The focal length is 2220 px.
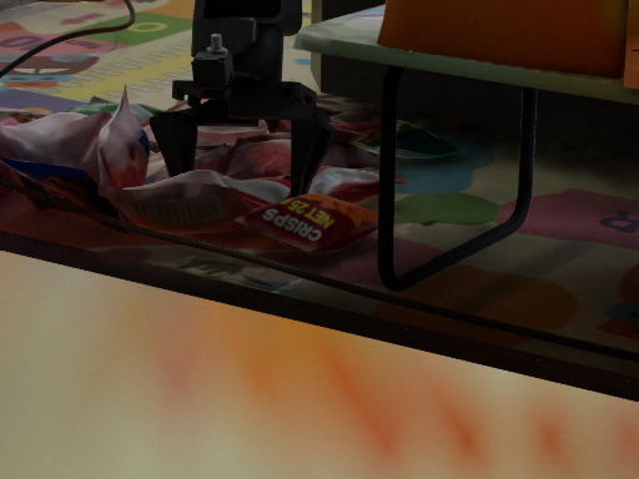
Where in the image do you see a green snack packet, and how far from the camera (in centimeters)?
[423, 146], 191.5 centimeters

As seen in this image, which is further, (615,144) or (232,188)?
(615,144)

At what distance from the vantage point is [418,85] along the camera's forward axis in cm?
196.7

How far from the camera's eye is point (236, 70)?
1.709 m

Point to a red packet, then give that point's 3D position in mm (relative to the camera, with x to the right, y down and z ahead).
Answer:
(297, 231), at (-16, -6, 1646)

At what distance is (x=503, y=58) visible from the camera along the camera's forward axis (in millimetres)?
1447

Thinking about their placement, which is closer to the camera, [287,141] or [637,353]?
[637,353]

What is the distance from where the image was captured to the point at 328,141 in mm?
1735

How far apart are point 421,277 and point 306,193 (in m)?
0.159

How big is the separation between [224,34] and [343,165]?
18.9 centimetres

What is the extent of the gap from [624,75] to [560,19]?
5.9 centimetres

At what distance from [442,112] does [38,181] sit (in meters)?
0.419

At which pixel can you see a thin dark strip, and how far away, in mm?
[457,317], 1522 mm

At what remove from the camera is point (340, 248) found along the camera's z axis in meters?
1.662

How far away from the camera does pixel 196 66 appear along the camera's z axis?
1637mm

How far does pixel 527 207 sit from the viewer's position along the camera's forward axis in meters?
1.735

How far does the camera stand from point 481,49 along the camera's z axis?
145.5 cm

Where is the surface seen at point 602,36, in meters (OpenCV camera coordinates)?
(0.180, -0.129, 1.410)

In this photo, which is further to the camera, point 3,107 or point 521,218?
point 3,107

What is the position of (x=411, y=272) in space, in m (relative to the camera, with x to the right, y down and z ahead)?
(0.066, 0.024, 1.602)
